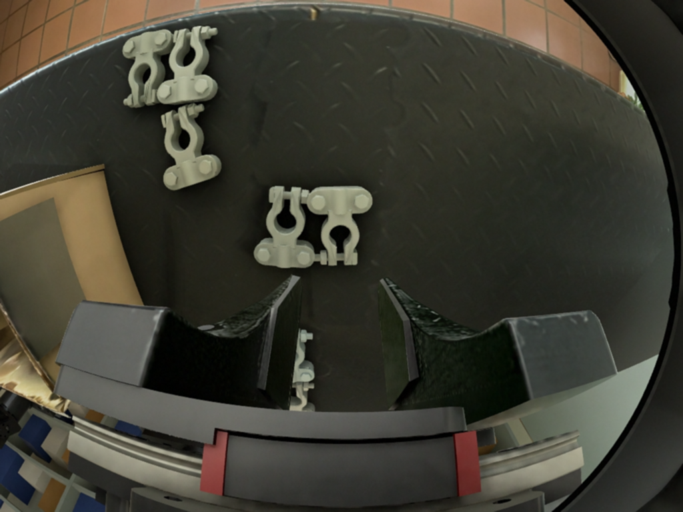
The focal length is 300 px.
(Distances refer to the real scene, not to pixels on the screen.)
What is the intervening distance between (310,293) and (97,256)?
0.630ft

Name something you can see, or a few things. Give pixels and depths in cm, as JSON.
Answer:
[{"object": "battery terminal clamp", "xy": [155, 43], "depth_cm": 15.1}]

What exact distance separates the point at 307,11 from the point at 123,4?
1543 millimetres

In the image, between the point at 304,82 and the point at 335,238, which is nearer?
the point at 304,82

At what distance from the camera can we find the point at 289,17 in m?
0.169

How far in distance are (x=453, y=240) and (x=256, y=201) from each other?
16.7 centimetres

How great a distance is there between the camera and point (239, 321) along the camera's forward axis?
0.279ft

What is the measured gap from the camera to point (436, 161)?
0.218 m

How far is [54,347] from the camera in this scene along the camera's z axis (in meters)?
0.127

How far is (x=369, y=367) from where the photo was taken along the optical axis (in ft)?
0.960

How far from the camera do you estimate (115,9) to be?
2.483 ft

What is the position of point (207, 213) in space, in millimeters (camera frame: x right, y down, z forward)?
(-109, -35, 223)

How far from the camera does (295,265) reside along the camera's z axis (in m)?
0.228

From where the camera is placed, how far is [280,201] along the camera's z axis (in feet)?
0.683

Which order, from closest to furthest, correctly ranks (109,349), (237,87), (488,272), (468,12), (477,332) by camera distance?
(109,349)
(477,332)
(237,87)
(488,272)
(468,12)

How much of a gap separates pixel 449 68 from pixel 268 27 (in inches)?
5.61

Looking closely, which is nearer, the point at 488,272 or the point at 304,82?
the point at 304,82

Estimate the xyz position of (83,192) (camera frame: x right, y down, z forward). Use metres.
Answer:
(-0.211, -0.052, 0.173)
